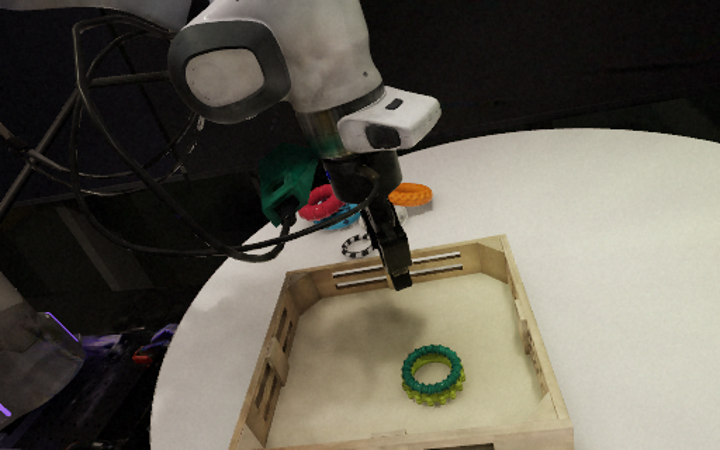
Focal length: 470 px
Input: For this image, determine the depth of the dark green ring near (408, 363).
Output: roughly 50.6 cm
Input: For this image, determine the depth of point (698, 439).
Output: roughly 38.9 cm
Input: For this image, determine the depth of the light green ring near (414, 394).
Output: roughly 48.6 cm
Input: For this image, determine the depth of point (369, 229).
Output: roughly 50.0 cm
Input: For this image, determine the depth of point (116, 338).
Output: roughly 84.8 cm
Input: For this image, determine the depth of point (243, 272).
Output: roughly 80.4 cm
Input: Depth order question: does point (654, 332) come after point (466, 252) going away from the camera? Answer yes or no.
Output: no
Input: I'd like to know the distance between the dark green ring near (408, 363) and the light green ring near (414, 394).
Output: roughly 3.3 cm
